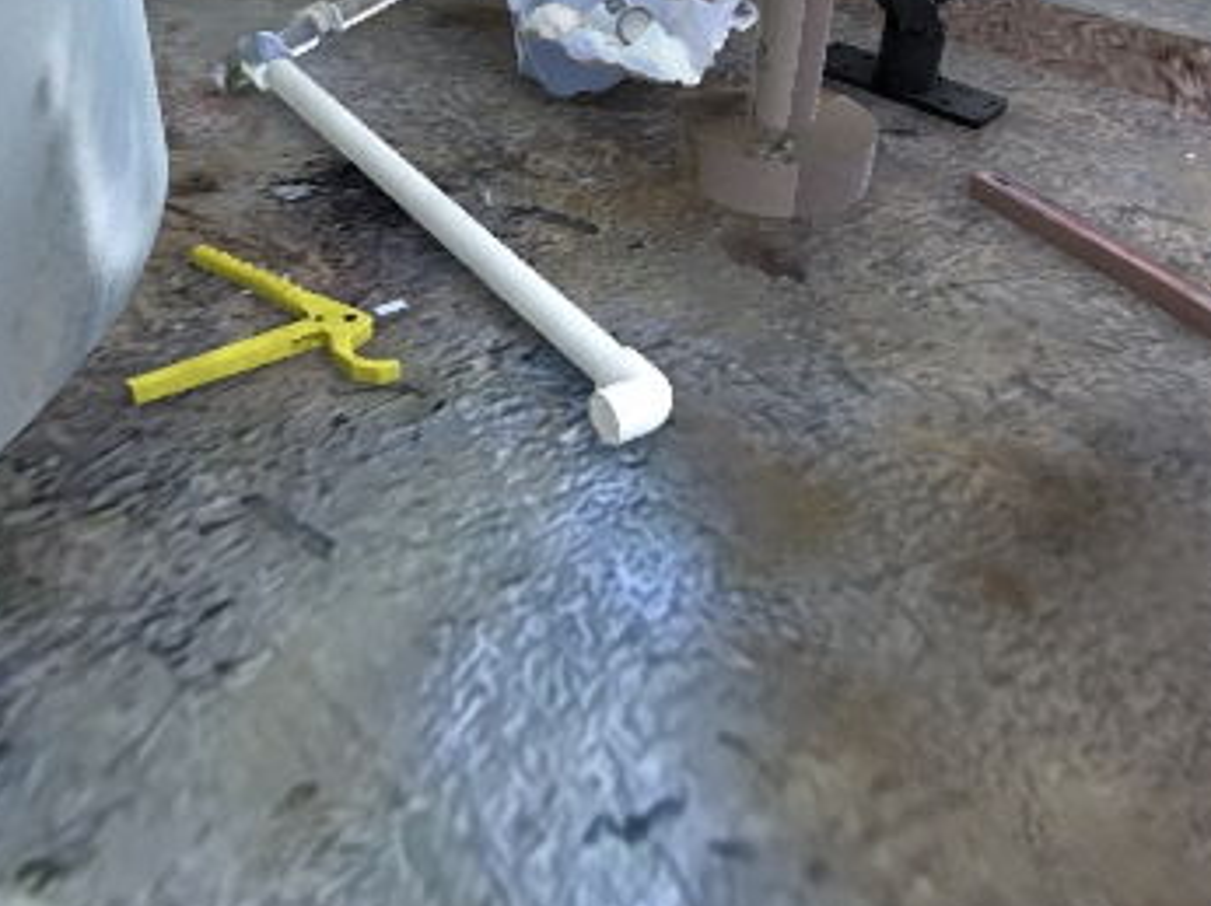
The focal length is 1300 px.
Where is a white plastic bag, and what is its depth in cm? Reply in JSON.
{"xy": [698, 22], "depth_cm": 125.5}
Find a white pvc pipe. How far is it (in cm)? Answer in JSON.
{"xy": [628, 400], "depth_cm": 81.3}
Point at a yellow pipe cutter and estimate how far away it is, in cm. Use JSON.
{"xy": [316, 313], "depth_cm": 90.0}
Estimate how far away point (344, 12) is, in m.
1.310
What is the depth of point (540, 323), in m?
0.897
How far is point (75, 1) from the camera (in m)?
0.500
